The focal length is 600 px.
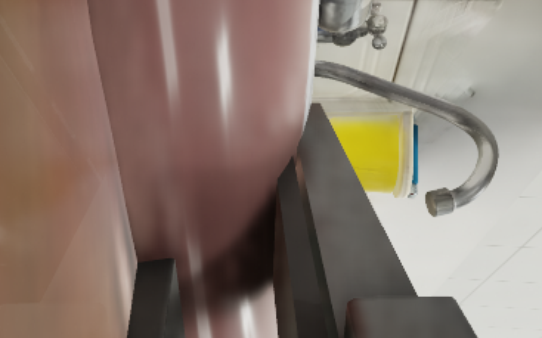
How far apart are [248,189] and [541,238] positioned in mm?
1292

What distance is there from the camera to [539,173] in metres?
0.977

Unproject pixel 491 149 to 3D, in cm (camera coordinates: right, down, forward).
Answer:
(18.8, -1.6, 52.6)

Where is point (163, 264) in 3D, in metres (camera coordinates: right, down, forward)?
(-0.009, 0.008, 0.048)

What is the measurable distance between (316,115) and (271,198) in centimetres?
1.9

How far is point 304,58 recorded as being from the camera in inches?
2.35

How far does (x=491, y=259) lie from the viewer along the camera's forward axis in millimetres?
1344

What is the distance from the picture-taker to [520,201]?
1073 millimetres

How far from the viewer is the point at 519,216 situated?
3.705ft

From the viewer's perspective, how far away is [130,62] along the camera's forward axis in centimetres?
3.6

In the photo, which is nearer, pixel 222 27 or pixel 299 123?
pixel 222 27

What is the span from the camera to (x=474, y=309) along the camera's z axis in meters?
1.732

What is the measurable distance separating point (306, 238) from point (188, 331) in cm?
1.6

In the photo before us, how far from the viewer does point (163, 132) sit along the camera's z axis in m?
0.040

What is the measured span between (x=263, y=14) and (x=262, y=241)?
25 mm

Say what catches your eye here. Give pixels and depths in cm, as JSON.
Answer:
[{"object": "curved metal tap spout", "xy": [474, 185], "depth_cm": 50.8}, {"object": "small metal valve handle", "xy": [377, 21], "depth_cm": 60.2}]

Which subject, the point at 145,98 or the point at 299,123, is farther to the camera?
the point at 299,123
